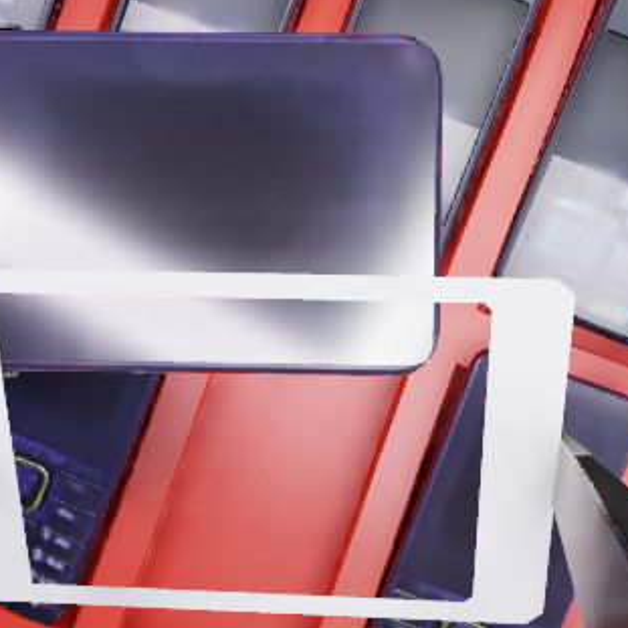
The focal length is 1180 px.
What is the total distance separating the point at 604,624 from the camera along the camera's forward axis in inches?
4.74

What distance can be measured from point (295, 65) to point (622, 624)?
101 millimetres

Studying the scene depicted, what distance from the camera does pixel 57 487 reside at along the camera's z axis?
0.365m

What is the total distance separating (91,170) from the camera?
0.182 m

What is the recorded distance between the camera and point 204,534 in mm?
382

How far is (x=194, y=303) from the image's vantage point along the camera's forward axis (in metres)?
0.184

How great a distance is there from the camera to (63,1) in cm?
36.4

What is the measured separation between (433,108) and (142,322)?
0.184 ft

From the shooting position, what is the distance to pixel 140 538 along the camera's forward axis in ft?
1.214

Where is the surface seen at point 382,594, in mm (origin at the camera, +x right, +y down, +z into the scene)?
(21, 86, 370)

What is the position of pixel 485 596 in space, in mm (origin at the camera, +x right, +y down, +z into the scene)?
(21, 35, 150)

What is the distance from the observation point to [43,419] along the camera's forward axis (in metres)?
0.363

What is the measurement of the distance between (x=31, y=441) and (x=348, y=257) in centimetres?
20.8

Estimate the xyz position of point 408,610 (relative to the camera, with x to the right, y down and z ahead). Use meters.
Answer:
(0.012, 0.037, 0.152)

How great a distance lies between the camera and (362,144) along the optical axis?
0.599 feet
